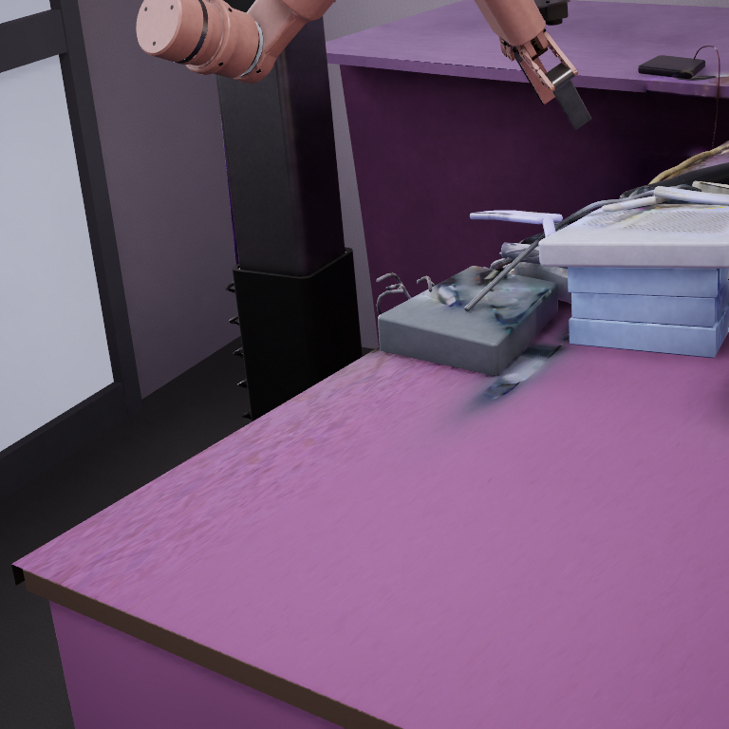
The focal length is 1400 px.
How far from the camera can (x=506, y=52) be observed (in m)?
1.487

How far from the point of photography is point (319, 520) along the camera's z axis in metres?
1.007

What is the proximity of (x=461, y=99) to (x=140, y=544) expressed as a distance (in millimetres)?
1559

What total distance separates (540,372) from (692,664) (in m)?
0.429

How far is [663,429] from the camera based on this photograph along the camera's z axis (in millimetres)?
1093

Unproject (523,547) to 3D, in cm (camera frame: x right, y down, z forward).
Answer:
(10.8, 12.4, 95.1)

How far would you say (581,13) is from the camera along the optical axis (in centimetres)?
258.5

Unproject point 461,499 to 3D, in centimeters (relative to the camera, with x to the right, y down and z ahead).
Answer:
(7.1, 9.8, 101.8)

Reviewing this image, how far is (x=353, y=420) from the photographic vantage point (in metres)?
1.152

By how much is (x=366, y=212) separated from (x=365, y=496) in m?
1.706

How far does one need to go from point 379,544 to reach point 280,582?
7.8 centimetres

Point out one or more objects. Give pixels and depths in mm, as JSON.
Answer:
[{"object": "black flat box", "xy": [667, 63], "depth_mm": 2094}, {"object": "white router", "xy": [616, 248], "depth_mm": 1197}, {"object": "grey box", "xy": [489, 325], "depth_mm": 1232}]

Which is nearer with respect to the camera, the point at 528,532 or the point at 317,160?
the point at 528,532

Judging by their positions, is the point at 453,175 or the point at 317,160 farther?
the point at 453,175

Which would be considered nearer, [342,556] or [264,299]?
[342,556]

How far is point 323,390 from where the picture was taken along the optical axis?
47.73 inches

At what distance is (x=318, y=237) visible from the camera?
6.689ft

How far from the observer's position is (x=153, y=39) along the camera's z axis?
1312 mm
